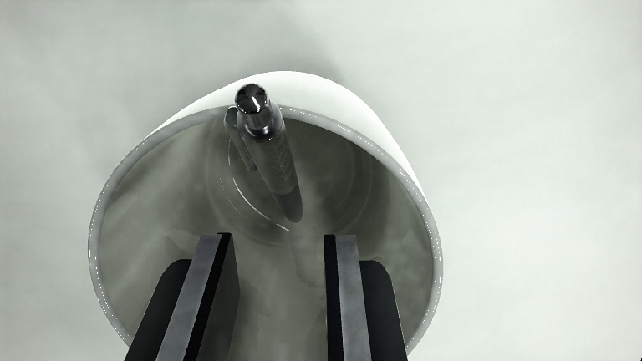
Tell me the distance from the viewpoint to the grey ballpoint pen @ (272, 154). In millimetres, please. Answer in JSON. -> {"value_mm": 92}
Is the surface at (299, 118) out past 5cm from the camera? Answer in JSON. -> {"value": true}
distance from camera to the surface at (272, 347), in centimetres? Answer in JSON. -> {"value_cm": 15.1}
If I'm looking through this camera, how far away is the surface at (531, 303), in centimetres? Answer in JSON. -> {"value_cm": 23.5}
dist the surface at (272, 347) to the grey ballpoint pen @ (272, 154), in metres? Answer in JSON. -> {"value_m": 0.086}
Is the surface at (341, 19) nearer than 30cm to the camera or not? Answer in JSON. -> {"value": true}
